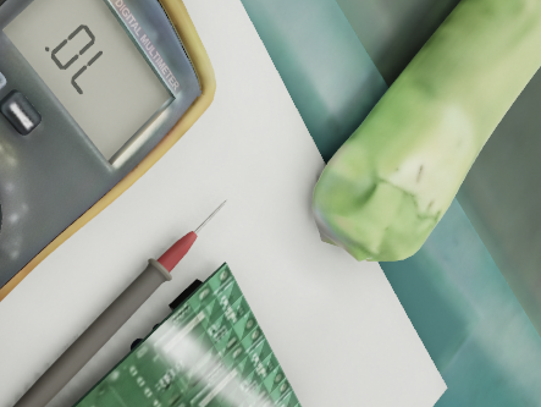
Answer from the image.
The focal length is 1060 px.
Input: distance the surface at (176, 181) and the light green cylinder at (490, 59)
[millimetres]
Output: 171 millimetres
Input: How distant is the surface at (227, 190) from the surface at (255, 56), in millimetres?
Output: 60 millimetres
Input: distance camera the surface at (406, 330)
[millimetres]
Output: 603 millimetres
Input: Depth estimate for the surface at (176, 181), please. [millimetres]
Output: 449 millimetres
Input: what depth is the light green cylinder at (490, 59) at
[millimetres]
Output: 513 millimetres
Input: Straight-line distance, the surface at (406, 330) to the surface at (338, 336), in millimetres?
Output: 58 millimetres
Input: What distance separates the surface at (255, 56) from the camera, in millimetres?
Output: 456 millimetres
